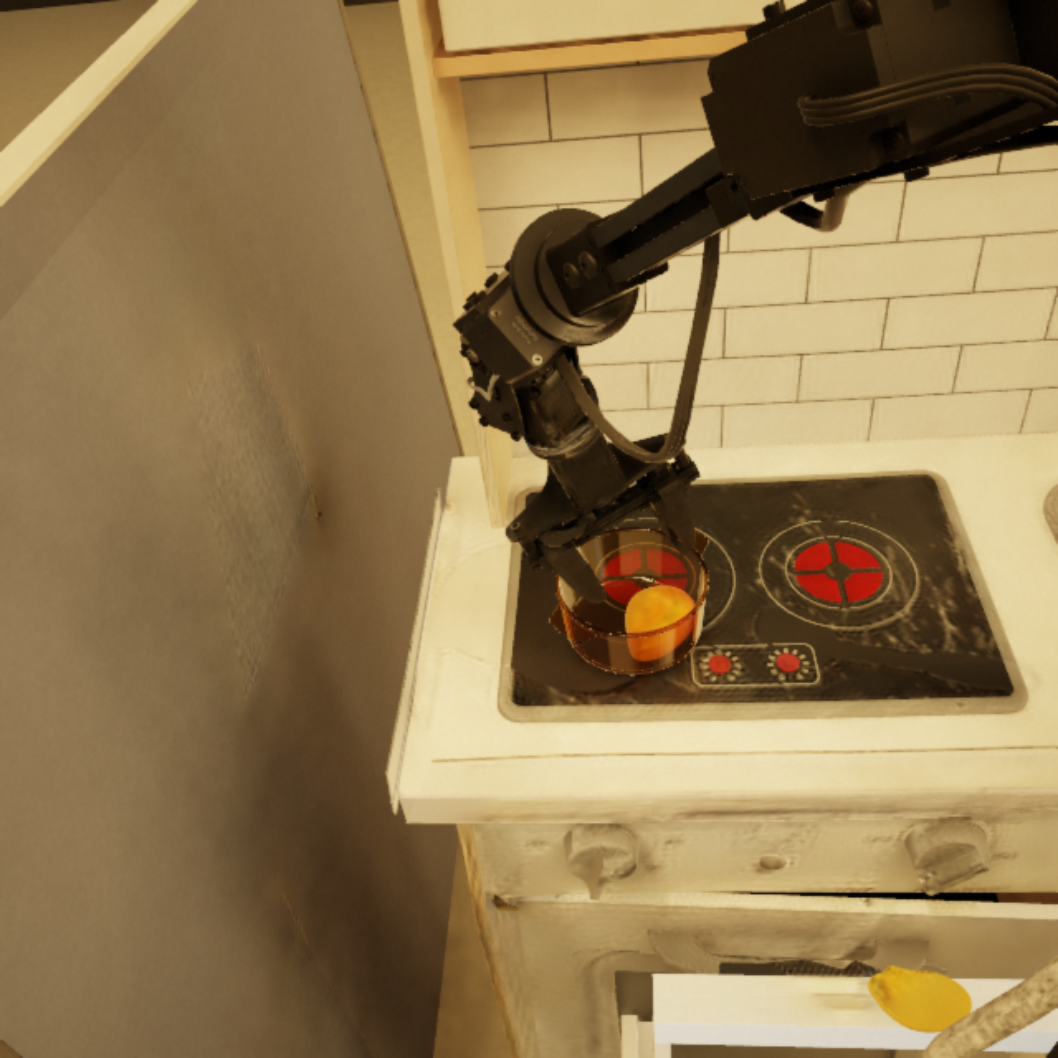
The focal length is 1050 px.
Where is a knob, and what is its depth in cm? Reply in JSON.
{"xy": [597, 843], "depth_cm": 55.1}
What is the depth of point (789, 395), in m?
0.693
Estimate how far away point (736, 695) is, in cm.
56.0
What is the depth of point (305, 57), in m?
0.980
